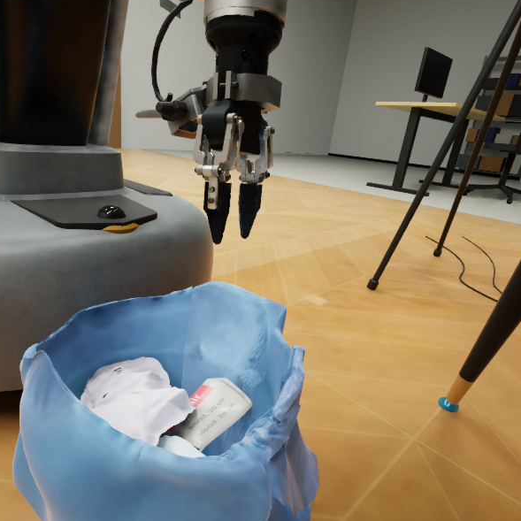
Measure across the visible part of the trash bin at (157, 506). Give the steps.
Physical span ≈ 22.8 cm
Edge pixels: (12, 466), (302, 436)
Span in the image = √((302 − 12)² + (466 − 436)²) = 292 px
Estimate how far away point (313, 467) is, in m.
0.266
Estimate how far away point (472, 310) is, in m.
1.009
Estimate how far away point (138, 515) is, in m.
0.214
